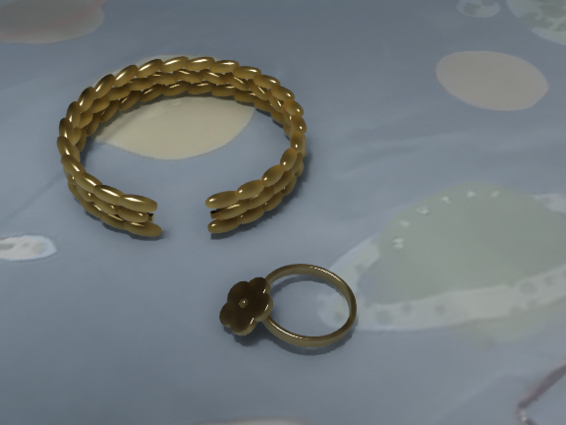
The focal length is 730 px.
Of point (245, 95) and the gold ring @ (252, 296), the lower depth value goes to the gold ring @ (252, 296).
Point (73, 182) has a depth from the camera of 6 inches.
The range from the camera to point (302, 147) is 6 inches.
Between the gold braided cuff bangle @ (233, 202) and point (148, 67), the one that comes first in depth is the gold braided cuff bangle @ (233, 202).
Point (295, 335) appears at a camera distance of 5 inches.
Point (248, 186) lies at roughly 6 inches from the camera.
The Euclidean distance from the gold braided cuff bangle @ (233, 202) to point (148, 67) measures 2 inches.
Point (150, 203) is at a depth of 6 inches.
